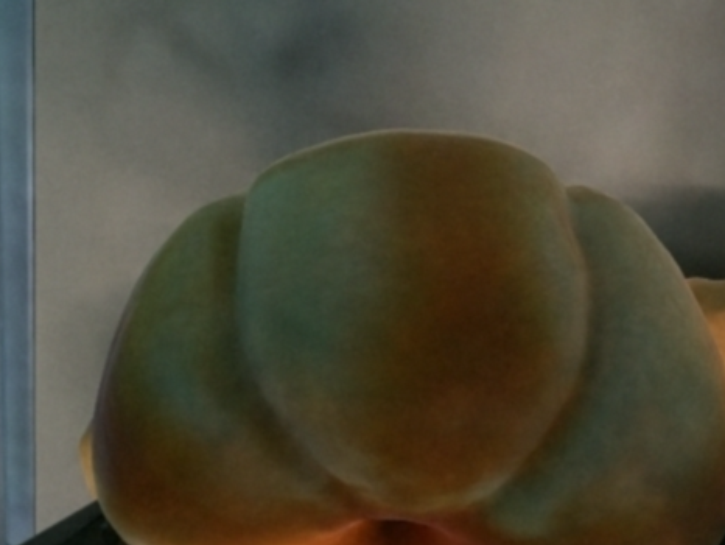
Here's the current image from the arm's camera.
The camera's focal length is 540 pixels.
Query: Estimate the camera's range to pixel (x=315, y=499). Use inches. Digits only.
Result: 2.4
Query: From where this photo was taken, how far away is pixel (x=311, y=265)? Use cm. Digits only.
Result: 5.4
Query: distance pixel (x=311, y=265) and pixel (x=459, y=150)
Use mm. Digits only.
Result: 25
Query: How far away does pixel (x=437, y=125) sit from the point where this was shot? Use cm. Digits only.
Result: 14.8
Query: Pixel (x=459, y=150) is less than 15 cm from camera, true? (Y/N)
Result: Y
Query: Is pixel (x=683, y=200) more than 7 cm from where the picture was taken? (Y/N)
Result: Y
